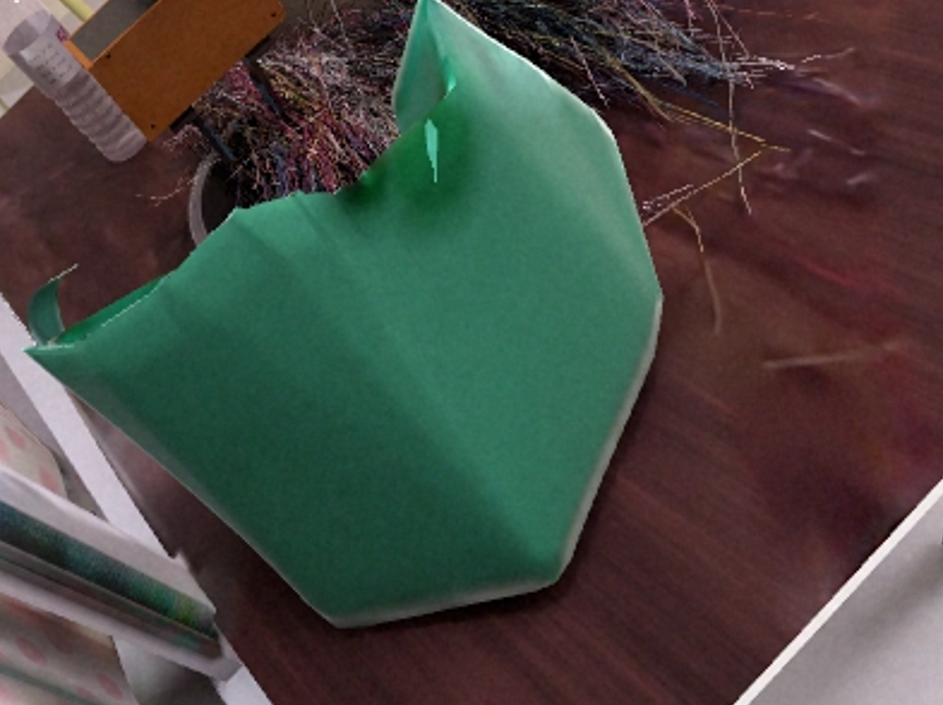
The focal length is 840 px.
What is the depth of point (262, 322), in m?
0.369
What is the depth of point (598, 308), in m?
0.466
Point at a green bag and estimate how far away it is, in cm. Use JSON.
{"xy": [471, 262], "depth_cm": 38.7}
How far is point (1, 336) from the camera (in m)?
1.000
